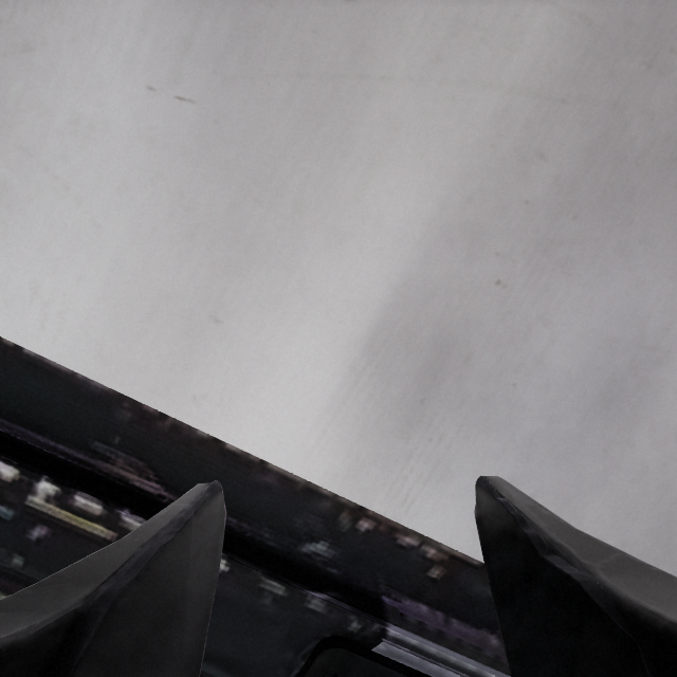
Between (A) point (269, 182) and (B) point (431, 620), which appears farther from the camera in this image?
(B) point (431, 620)

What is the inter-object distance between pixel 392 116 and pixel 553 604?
161 millimetres

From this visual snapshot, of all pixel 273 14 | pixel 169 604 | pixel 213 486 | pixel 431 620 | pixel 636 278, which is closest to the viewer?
pixel 169 604

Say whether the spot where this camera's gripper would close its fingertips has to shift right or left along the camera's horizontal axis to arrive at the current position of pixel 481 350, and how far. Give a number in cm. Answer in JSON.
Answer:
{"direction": "right", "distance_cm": 5.3}

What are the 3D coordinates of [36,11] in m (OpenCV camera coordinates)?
(-0.096, -0.104, 0.191)

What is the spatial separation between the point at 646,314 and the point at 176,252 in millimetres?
175

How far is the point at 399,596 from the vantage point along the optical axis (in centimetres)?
27.4

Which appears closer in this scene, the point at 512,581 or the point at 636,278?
the point at 512,581

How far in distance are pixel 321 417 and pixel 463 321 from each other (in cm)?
6.6

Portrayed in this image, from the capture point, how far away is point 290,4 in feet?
0.630

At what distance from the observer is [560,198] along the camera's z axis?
211 mm

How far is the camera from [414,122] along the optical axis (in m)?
0.203

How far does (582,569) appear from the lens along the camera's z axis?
0.281 ft

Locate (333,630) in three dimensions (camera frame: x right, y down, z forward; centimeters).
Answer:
(-0.2, 12.7, 26.0)

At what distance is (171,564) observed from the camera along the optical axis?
10.5 centimetres

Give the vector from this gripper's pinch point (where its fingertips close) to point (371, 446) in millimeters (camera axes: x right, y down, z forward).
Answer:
(12, 12, 98)

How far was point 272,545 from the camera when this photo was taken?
26.5 cm

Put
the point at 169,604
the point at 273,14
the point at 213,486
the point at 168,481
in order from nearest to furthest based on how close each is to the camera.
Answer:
the point at 169,604 → the point at 213,486 → the point at 273,14 → the point at 168,481

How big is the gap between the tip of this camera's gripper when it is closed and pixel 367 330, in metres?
0.091

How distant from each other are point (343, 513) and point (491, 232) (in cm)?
13.4

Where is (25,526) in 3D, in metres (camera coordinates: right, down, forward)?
(-0.126, 0.076, 0.243)

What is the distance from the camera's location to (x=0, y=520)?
0.793 ft

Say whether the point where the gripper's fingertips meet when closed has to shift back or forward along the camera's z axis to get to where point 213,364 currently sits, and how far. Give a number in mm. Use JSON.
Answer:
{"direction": "forward", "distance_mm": 87}

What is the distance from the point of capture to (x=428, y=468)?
0.241 m

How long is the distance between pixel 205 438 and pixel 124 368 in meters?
0.045

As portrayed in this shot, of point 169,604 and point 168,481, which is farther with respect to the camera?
point 168,481

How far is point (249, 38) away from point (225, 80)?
0.59 inches
